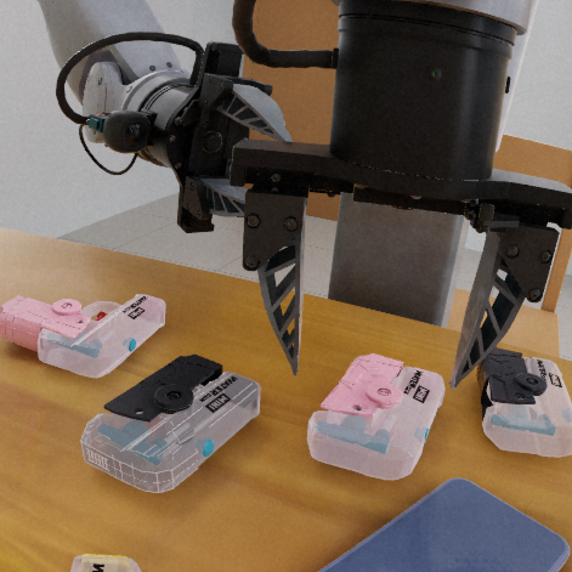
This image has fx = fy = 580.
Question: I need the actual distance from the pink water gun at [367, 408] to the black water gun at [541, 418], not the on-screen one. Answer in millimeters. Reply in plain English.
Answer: In the real scene, the pink water gun at [367, 408] and the black water gun at [541, 418] are separated by 103 millimetres, point to point.

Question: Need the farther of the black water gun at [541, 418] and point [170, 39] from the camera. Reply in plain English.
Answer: As for the black water gun at [541, 418] and point [170, 39], the farther away is point [170, 39].

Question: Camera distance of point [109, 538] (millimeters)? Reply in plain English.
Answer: Seen from the camera, point [109, 538] lies at a depth of 233 millimetres.

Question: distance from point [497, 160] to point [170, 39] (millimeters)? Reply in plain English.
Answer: A string stretched from point [497, 160] to point [170, 39] would measure 1050 millimetres.

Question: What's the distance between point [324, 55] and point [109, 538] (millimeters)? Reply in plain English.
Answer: Point [109, 538] lies at a distance from point [324, 55] of about 220 millimetres.

